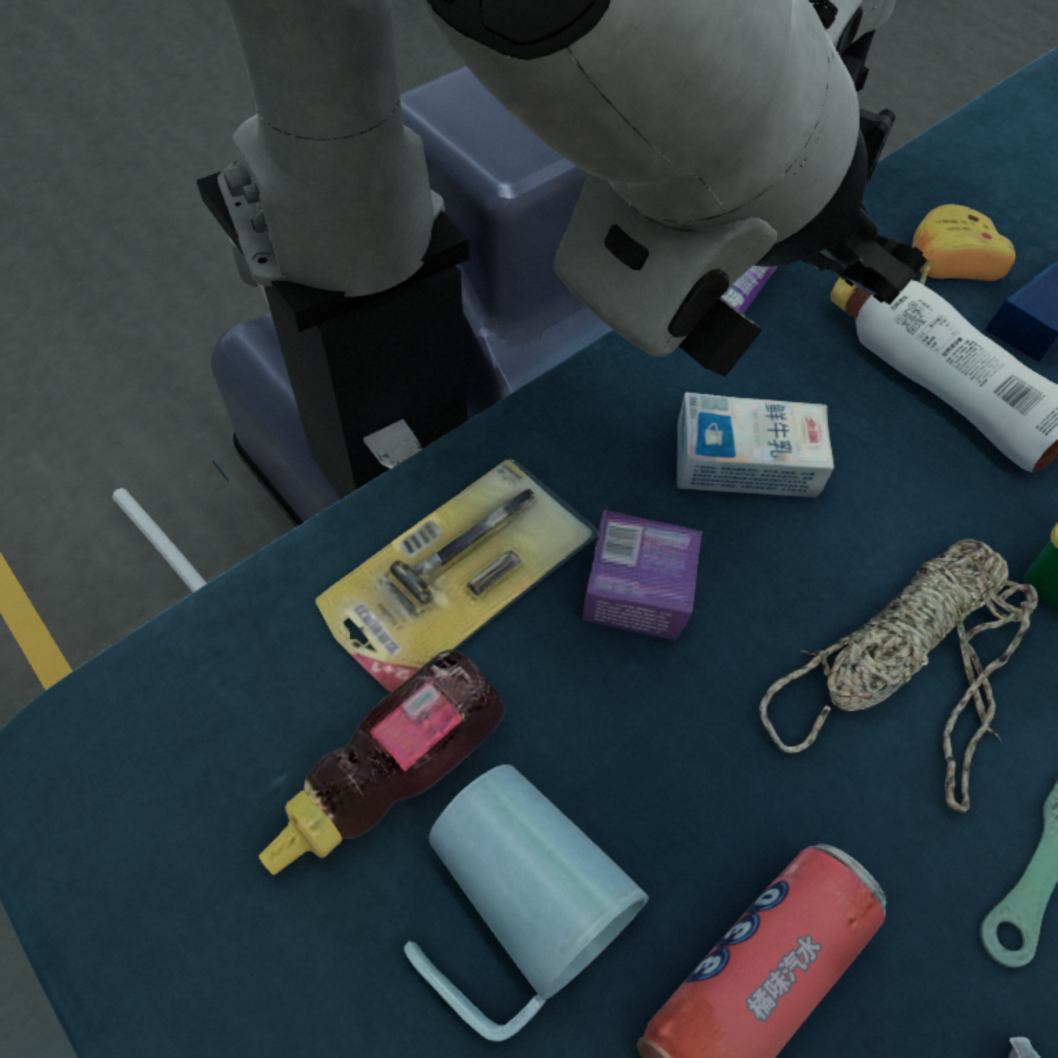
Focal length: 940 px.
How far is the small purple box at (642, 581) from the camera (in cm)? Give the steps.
Physical size ≈ 7.7 cm
Edges: (632, 630), (656, 520)
Size in pixels = sqrt((656 - 632)^2 + (630 - 520)^2) = 113 px
Depth = focal length * physical size / size in pixels = 940 * 7.7 / 113 = 64.1 cm
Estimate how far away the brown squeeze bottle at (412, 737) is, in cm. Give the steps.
Physical size ≈ 12.2 cm
Edges: (323, 812), (486, 677)
Size in pixels = sqrt((486 - 323)^2 + (812 - 677)^2) = 212 px
Depth = focal length * physical size / size in pixels = 940 * 12.2 / 212 = 54.1 cm
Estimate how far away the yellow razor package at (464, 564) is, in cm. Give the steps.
Physical size ≈ 19.5 cm
Edges: (347, 651), (559, 496)
Size in pixels = sqrt((559 - 347)^2 + (651 - 496)^2) = 263 px
Depth = focal length * physical size / size in pixels = 940 * 19.5 / 263 = 69.7 cm
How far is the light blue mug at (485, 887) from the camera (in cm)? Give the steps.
Physical size ≈ 11.5 cm
Edges: (430, 832), (575, 976)
Size in pixels = sqrt((575 - 430)^2 + (976 - 832)^2) = 204 px
Depth = focal length * physical size / size in pixels = 940 * 11.5 / 204 = 53.0 cm
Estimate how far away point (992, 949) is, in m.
0.543
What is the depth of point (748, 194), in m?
0.323
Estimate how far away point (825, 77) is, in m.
0.311
